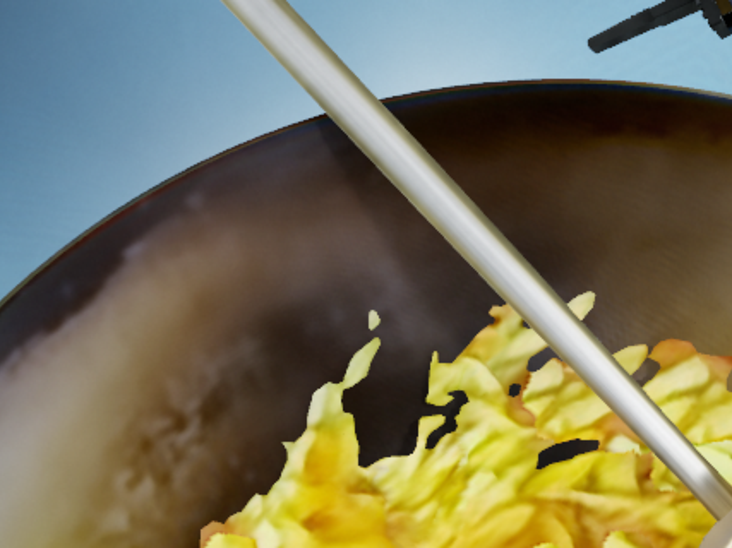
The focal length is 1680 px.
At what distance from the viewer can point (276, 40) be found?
2.586 feet

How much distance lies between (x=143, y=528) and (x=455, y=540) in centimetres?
15.3

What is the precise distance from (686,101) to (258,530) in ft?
0.974

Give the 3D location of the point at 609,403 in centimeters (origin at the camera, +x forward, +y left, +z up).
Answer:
(78.7, -11.4, -6.1)

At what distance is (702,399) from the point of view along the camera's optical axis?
836 millimetres

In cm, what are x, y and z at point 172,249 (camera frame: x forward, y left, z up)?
(80.5, 9.3, 1.2)

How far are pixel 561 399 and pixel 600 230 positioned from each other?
8.9cm

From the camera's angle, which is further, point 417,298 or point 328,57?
point 417,298

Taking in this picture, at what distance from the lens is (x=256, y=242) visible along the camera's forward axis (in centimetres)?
82.0

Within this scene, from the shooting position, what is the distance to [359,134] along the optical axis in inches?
31.00

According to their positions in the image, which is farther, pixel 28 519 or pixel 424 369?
pixel 424 369

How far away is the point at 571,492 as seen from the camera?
2.693 feet

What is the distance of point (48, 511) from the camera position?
2.606 feet

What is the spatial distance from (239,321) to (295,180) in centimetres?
7.6

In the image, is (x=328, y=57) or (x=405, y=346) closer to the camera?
(x=328, y=57)

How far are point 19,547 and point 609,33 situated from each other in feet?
1.333

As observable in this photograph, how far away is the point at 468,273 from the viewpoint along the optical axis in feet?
2.774

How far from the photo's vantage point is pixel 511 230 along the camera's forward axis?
0.837 metres

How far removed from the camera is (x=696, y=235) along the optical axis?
82.3 centimetres

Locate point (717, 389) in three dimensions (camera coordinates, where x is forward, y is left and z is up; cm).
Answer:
(83.4, -17.5, -5.8)

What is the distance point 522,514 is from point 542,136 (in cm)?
18.6
